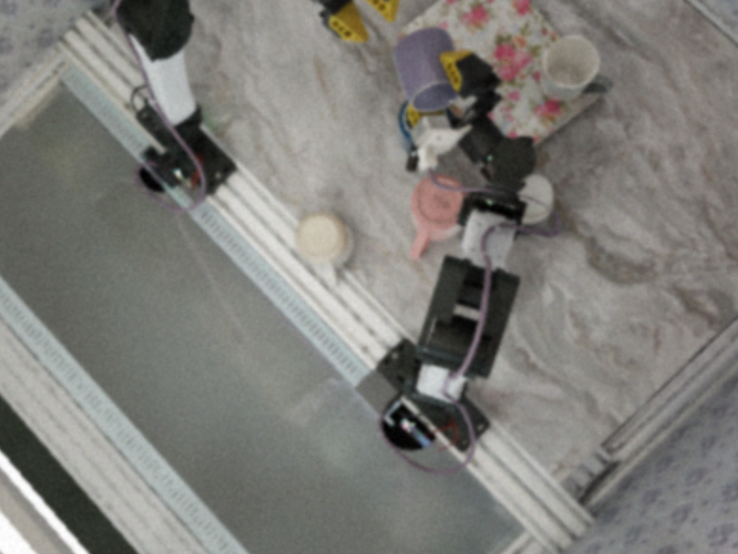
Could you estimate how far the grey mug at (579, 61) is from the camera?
Close to 1.29 metres.
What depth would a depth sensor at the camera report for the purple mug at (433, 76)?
Somewhere near 1.09 metres.
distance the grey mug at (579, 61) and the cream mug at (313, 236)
approx 0.51 metres
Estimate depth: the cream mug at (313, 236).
Around 1.24 metres.
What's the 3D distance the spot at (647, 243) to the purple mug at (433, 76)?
roughly 0.47 metres
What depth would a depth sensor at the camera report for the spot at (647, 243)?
Its depth is about 1.30 metres.
